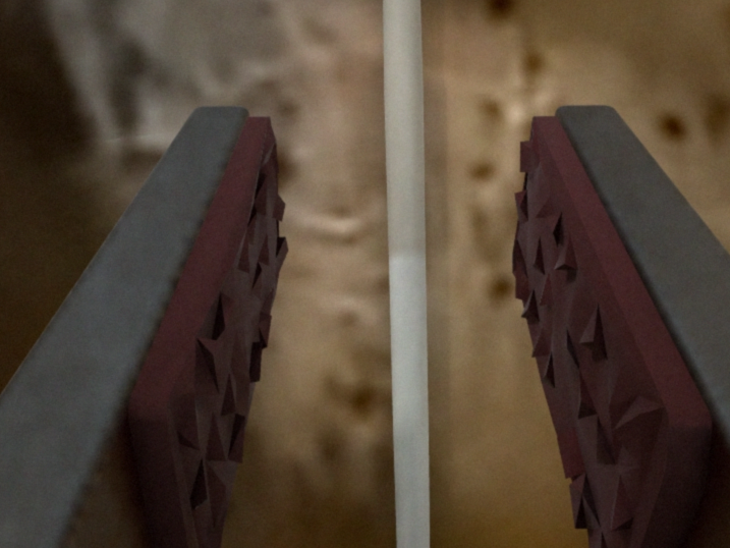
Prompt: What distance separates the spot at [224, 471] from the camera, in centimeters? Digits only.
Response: 4.9

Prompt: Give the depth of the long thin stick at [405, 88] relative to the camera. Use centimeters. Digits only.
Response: 9.2

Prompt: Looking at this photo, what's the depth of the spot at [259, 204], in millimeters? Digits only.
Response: 61

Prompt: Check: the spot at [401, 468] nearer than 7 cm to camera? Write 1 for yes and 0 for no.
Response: 0

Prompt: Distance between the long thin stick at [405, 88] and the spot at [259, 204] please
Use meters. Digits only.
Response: 0.038

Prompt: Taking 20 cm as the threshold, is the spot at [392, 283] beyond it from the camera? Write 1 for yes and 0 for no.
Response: 0

